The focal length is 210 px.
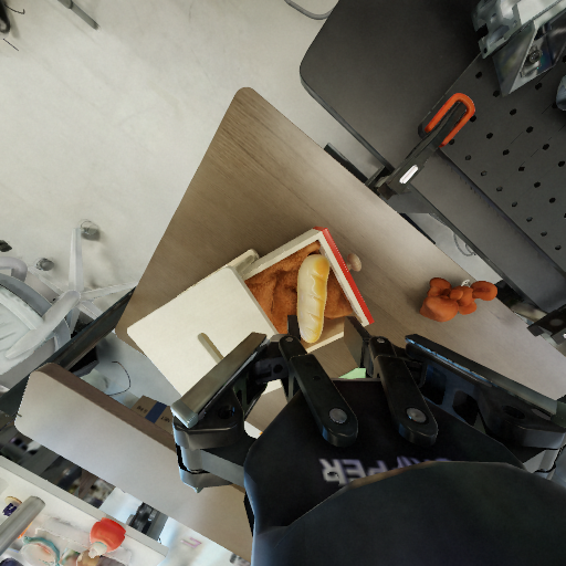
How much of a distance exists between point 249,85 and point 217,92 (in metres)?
0.133

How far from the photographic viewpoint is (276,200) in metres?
0.283

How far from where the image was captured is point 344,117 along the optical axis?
24.0 centimetres

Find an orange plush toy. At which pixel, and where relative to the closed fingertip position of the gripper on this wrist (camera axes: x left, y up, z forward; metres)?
[444, 297], offset (-0.175, 0.015, 0.099)

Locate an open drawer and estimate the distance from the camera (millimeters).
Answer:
[362,311], 226 millimeters

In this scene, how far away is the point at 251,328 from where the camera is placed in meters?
0.222

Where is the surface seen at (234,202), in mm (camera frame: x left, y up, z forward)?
(66, 109, 291)

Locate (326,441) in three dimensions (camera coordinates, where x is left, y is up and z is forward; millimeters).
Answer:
(-14, -49, 66)

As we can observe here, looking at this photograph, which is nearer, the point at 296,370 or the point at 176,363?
the point at 296,370

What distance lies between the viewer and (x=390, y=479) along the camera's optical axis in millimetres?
36

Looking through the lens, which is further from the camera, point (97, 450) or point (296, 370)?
point (97, 450)

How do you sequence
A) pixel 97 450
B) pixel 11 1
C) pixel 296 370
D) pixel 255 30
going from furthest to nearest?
1. pixel 11 1
2. pixel 255 30
3. pixel 97 450
4. pixel 296 370

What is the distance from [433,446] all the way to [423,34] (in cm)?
34.2

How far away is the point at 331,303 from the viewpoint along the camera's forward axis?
24.8cm

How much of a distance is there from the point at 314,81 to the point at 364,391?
0.302m

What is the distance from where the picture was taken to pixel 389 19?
21.0cm

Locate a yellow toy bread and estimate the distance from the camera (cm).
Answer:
[312,297], 22.3 cm

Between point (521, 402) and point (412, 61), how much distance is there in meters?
0.308

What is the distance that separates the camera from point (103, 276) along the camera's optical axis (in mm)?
1172

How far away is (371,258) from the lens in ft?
0.960
